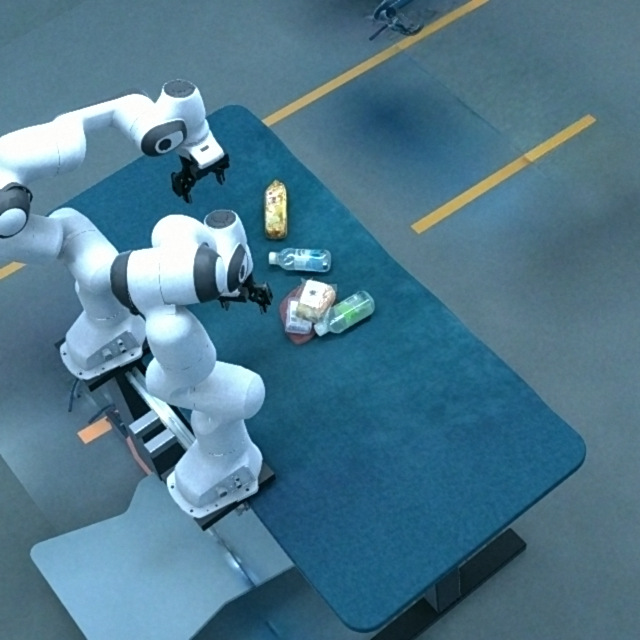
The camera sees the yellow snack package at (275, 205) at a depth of 3.24 meters.
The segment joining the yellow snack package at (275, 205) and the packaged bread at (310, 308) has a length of 0.41 meters.
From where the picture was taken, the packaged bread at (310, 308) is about 2.95 meters away.
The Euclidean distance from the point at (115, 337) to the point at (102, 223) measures 0.48 meters.
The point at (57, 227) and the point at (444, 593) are 1.40 meters apart.
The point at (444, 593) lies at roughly 3.20 meters from the camera.
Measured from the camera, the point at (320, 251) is 3.09 meters away.
